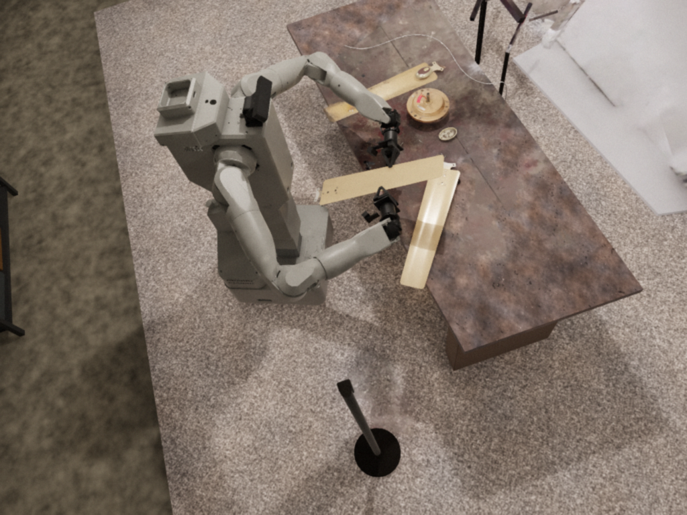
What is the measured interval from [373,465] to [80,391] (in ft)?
5.205

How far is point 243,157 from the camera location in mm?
2036

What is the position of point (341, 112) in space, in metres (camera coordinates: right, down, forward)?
(-0.011, -0.697, 2.737)

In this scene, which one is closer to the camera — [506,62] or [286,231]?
[286,231]

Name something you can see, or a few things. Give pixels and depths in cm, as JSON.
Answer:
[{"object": "beige fan blade", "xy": [415, 171], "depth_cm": 222.0}, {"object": "tan motor housing", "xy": [427, 100], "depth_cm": 259.8}]

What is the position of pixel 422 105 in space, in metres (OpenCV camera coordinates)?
(0.362, -0.697, 2.605)

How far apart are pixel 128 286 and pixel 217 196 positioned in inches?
58.57

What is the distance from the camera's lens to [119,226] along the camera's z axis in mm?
3433

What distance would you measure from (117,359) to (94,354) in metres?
0.140

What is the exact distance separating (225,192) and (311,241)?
3.256 ft

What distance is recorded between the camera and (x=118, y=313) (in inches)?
124.81

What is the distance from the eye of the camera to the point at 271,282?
1931 mm

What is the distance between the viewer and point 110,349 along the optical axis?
3080mm

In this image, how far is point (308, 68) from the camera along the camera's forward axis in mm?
2459

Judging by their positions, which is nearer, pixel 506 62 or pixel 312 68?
pixel 312 68

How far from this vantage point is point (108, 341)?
310.1 centimetres

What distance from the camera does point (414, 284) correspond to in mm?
2300

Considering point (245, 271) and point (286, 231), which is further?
point (245, 271)
